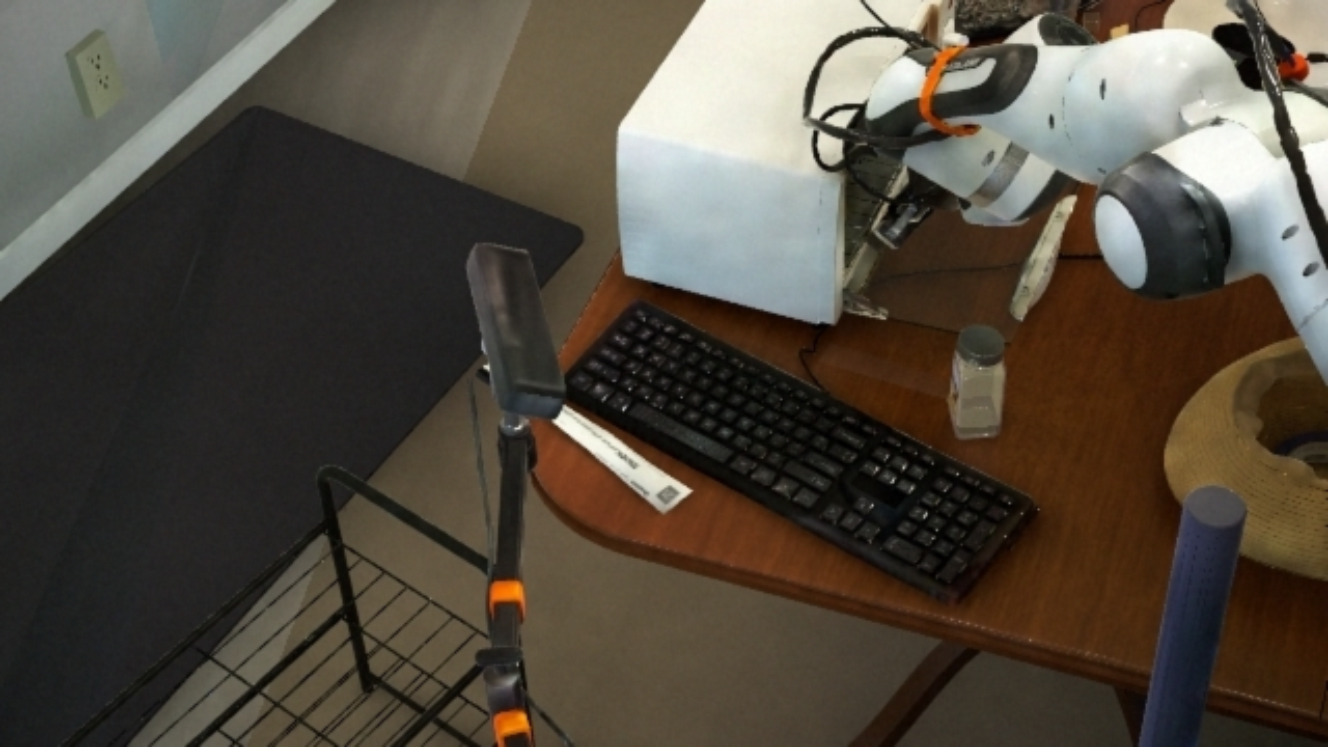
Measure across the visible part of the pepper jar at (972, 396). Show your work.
Actual size ≈ 5.5 cm
Edges: (948, 394), (1004, 400)
Size in pixels = √((1004 − 948)² + (400 − 394)²) = 56 px
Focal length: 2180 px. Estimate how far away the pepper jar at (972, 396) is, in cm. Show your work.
Depth = focal length × actual size / size in pixels = 2180 × 5.5 / 56 = 214.1 cm
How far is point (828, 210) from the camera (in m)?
2.013
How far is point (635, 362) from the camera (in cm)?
209.8
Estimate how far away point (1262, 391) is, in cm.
194.1
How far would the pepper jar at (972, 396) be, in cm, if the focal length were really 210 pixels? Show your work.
Depth = focal length × actual size / size in pixels = 210 × 5.5 / 56 = 20.6 cm
